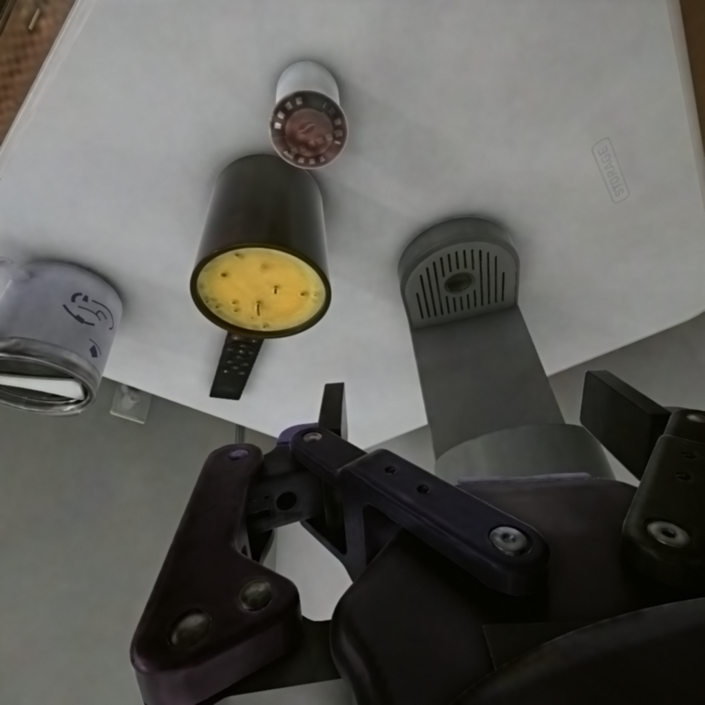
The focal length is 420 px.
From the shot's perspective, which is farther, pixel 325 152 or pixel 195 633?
pixel 325 152

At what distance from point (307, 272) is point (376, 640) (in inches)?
9.28

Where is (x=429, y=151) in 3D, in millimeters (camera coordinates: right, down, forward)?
(57, -148, 311)

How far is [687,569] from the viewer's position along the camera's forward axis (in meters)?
0.063

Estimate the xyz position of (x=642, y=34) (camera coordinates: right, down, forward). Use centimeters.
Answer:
(17.8, -19.4, 26.0)

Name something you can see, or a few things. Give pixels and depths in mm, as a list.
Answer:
- dark cylindrical container (254, 256): 261 mm
- small coffee pod (307, 127): 245 mm
- black remote control (230, 384): 525 mm
- tumbler mug (37, 318): 328 mm

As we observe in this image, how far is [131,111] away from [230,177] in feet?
0.237

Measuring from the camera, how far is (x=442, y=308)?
419 millimetres

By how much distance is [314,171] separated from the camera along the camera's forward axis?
0.317m

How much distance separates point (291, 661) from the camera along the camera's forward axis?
6.5 centimetres

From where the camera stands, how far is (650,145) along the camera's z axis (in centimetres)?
32.0

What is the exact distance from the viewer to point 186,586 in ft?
0.227

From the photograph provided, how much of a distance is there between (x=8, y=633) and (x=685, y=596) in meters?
0.922

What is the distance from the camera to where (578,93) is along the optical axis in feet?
0.936

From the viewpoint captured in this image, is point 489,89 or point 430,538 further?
point 489,89

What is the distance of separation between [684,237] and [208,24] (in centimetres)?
43.0

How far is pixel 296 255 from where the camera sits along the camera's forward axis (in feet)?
0.825

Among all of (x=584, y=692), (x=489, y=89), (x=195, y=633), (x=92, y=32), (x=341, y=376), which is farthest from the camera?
(x=341, y=376)
